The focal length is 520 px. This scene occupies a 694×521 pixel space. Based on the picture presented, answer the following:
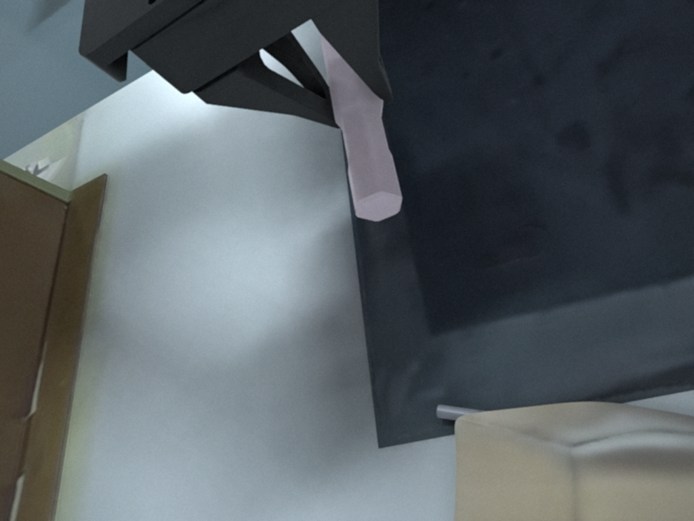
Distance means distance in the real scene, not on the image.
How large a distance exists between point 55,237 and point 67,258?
1.00 inches

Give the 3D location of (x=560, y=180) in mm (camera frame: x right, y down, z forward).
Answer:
(96, -36, 234)

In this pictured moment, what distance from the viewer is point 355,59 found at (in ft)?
0.59

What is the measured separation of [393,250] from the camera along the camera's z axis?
26.4cm

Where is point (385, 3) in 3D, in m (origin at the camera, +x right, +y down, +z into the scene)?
(0.025, -0.166, 0.336)

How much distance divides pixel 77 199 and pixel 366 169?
327 mm

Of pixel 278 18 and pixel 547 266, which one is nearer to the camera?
pixel 278 18

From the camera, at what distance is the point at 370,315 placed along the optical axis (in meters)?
0.26

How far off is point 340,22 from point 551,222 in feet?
0.42

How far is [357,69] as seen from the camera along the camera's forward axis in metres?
0.19

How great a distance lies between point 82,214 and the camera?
16.41 inches

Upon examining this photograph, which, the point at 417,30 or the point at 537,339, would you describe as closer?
the point at 537,339

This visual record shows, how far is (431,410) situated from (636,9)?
21.1cm

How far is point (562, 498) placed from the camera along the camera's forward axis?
0.18 meters

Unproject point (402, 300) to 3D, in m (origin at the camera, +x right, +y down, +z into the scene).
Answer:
(0.027, 0.019, 0.251)

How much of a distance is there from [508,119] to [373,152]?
0.10 metres

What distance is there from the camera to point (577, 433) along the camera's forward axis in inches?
7.34

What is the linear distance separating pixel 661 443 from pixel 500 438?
2.16 inches

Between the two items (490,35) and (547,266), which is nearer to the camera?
(547,266)

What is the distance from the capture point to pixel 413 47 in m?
0.31

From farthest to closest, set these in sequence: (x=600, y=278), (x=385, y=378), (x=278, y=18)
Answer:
1. (x=385, y=378)
2. (x=600, y=278)
3. (x=278, y=18)

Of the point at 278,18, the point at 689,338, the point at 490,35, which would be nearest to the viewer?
the point at 278,18

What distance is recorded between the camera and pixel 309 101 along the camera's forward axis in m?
0.21
